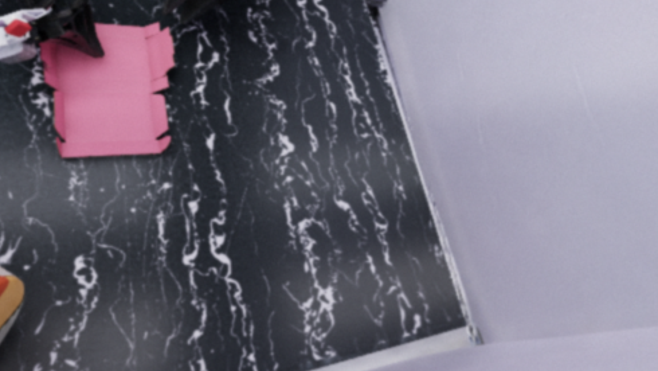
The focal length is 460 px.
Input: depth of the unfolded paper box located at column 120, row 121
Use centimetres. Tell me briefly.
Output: It's about 65.7 centimetres away.
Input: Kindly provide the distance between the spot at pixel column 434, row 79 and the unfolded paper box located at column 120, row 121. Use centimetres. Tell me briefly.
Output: Roughly 56.4 centimetres.
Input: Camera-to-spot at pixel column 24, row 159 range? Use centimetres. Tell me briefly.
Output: Looks like 59.3 centimetres.
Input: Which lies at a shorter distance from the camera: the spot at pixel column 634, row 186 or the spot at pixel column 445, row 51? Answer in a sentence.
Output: It looks like the spot at pixel column 634, row 186 is nearer.
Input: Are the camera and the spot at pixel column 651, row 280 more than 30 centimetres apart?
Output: yes
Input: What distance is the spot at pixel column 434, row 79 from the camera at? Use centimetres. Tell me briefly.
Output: It's about 87.8 centimetres away.
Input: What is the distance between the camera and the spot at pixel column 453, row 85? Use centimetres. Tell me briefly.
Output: Looks like 83.5 centimetres.
